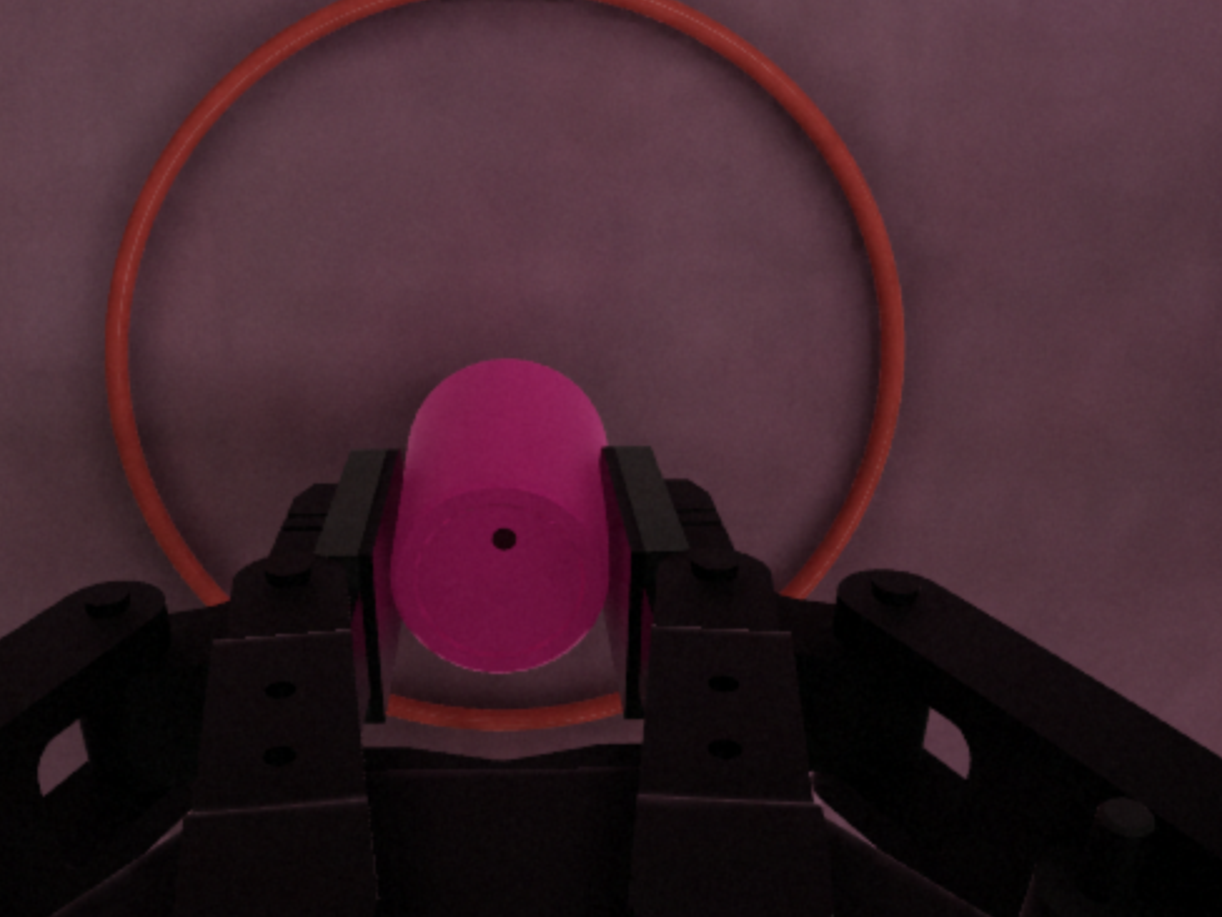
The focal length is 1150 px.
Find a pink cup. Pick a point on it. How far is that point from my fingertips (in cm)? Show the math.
Where the fingertips would meet: at (502, 530), depth ≈ 15.6 cm
Pink cup: at (494, 559), depth ≈ 14.0 cm
Forward = object depth − fingertip depth = 14.0 − 15.6 = -1.6 cm
Right of the fingertips ≈ 0.0 cm
Down from the fingertips ≈ 0.4 cm
Straight-line distance = √(forward² + right² + down²) = √((-1.6)² + 0.0² + 0.4²) = 1.6 cm
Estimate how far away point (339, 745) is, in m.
0.08
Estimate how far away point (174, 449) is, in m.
0.20
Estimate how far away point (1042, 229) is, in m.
0.20
